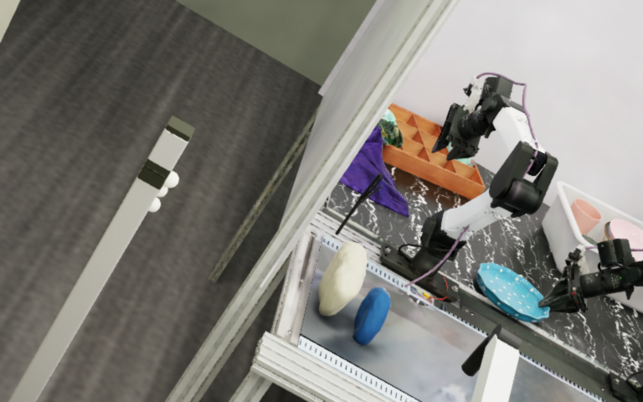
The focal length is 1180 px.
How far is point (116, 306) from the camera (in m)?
3.27
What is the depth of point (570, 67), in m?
3.21
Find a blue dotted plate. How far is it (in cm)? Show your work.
Location: (514, 304)
Edges: (478, 270), (547, 317)
Apparent span = √((547 - 478)² + (317 - 270)²) = 83 px
Actual span ≈ 19.2 cm
Depth = focal length × actual span / apparent span = 1180 × 19.2 / 83 = 273.0 cm
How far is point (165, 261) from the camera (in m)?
3.56
